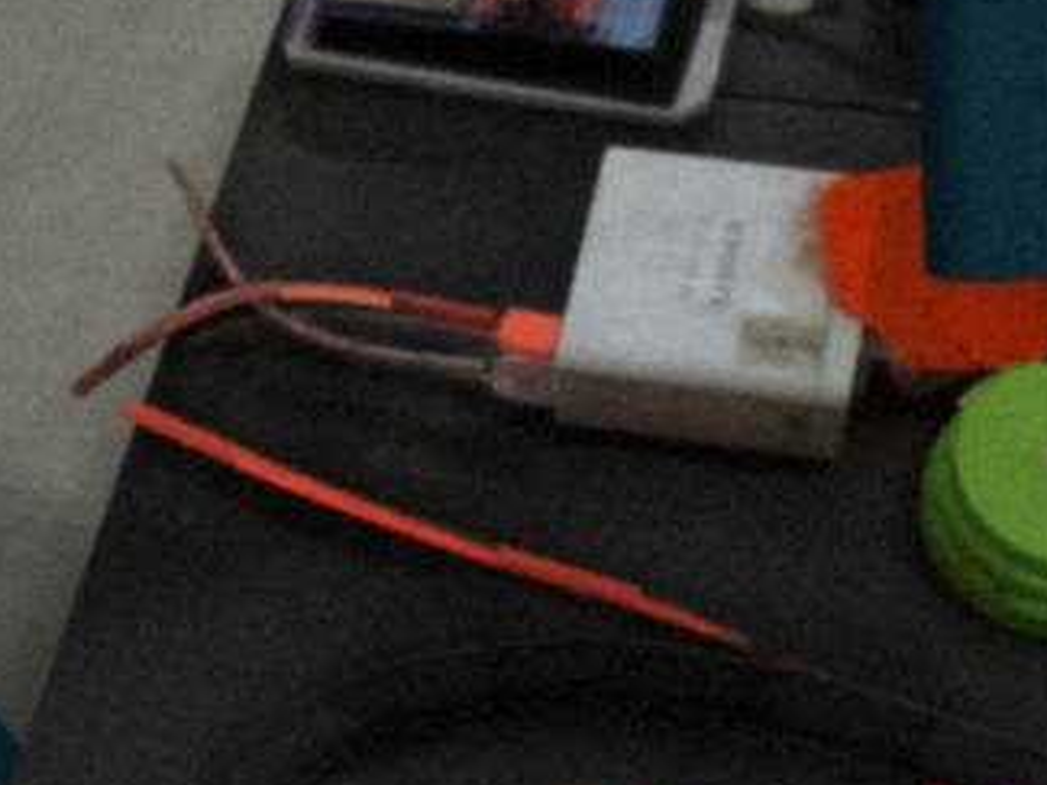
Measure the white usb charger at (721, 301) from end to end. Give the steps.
Physical span ≈ 8.5 cm
Edges: (575, 281), (862, 321)
Apparent span = sqrt((862 - 575)^2 + (321 - 281)^2) = 290 px
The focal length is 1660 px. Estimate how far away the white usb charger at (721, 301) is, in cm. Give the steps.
Depth = focal length * physical span / apparent span = 1660 * 8.5 / 290 = 48.7 cm
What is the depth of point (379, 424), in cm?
49.9
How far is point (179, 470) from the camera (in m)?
0.491
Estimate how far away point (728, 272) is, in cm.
49.1
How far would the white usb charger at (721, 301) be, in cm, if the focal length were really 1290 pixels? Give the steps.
Depth = focal length * physical span / apparent span = 1290 * 8.5 / 290 = 37.8 cm
